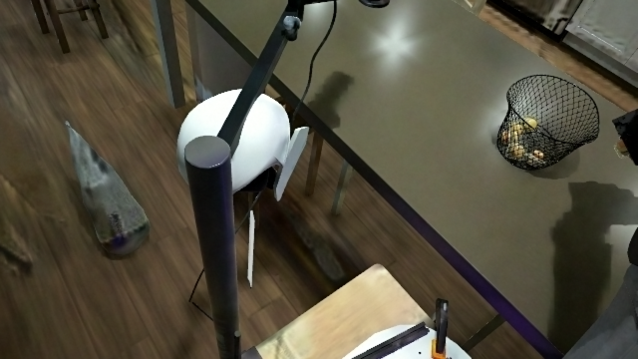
please estimate depth for the black mesh basket at pixel (592, 138)
Maybe 802 millimetres.
please estimate depth for the spot at pixel (285, 155)
Maybe 437 millimetres.
please estimate depth for the spot at pixel (396, 42)
Maybe 1091 millimetres.
please estimate depth for the spot at pixel (342, 240)
Maybe 1780 millimetres.
please estimate depth for the spot at pixel (199, 332)
Maybe 1484 millimetres.
